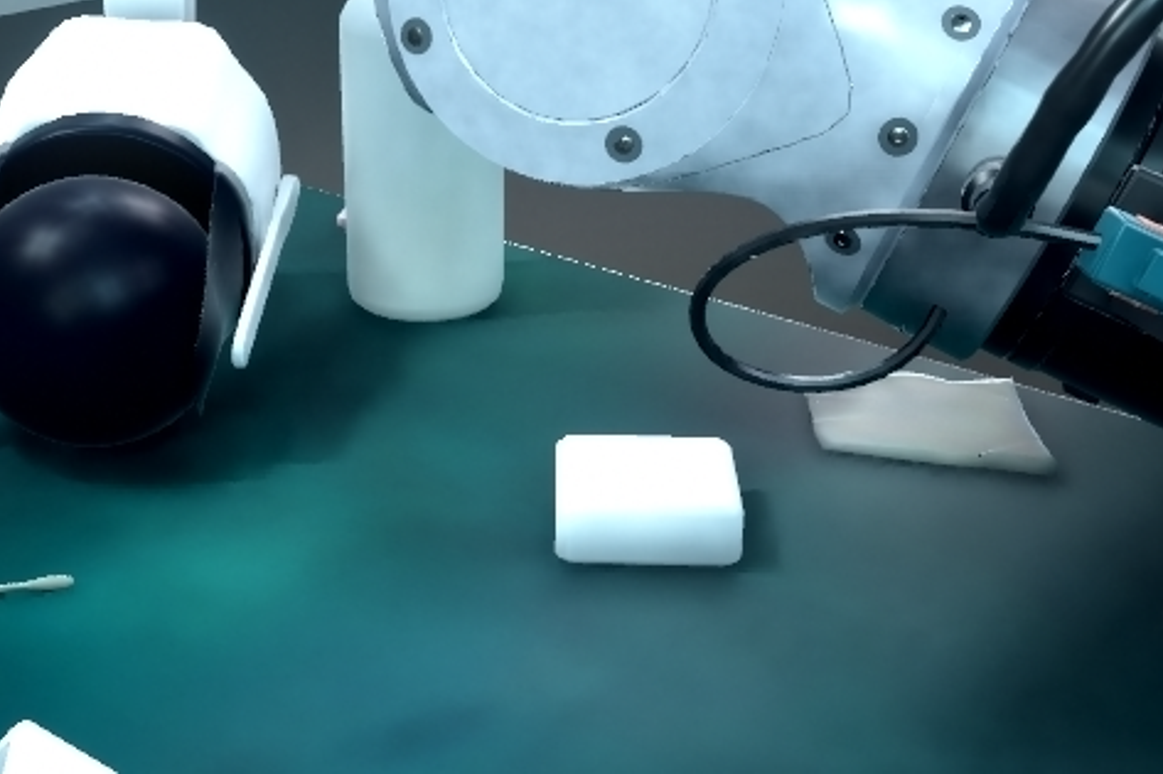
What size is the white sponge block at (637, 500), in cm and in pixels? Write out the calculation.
Real size ≈ 5.7 cm
Edges: (555, 500), (740, 500)
Apparent size = 740 - 555 = 185 px
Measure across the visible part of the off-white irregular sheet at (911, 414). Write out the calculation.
Real size ≈ 7.9 cm
Edges: (809, 404), (1032, 427)
Apparent size = sqrt((1032 - 809)^2 + (427 - 404)^2) = 224 px
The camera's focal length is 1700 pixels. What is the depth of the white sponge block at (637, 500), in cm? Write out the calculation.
Depth = focal length * real size / apparent size = 1700 * 5.7 / 185 = 52.4 cm
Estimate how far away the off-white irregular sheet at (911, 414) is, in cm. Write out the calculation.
Depth = focal length * real size / apparent size = 1700 * 7.9 / 224 = 60.0 cm
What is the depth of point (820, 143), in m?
0.30
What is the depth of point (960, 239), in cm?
30.5
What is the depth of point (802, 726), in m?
0.45
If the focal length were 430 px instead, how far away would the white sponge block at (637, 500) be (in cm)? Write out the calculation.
Depth = focal length * real size / apparent size = 430 * 5.7 / 185 = 13.2 cm
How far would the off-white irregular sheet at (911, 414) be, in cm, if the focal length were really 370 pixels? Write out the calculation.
Depth = focal length * real size / apparent size = 370 * 7.9 / 224 = 13.0 cm
